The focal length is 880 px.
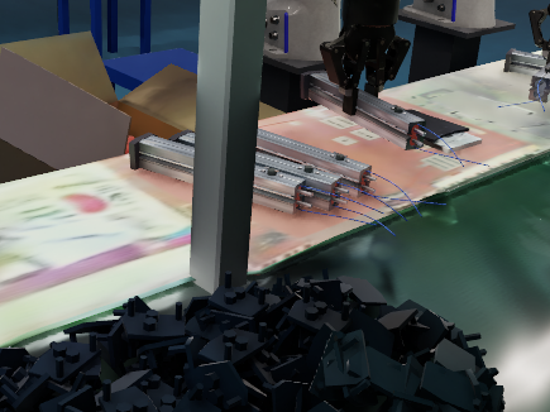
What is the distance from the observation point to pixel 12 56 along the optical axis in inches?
56.63

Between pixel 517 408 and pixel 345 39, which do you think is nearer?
pixel 517 408

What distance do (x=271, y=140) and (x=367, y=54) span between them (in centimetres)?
17.0

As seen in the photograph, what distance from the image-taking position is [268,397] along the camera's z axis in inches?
25.79

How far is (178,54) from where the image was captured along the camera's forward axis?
258.9 centimetres

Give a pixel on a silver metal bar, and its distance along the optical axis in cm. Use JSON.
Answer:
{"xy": [383, 121], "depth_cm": 114.6}

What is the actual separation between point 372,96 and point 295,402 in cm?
63.2

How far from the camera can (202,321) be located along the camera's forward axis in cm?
74.9

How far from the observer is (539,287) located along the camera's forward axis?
93.7 centimetres

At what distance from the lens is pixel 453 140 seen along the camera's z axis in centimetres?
129.4

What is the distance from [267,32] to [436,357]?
3.676 ft

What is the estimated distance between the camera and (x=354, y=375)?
618 mm

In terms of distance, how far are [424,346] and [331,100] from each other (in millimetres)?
550

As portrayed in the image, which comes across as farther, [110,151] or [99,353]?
[110,151]

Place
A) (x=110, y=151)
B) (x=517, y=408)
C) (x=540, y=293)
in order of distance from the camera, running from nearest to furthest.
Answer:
(x=517, y=408) → (x=540, y=293) → (x=110, y=151)

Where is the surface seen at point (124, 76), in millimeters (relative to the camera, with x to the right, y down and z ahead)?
(-406, -349, 2385)

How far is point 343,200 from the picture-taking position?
1057mm

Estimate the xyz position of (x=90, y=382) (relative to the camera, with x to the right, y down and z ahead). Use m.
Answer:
(-0.142, 0.136, 0.685)
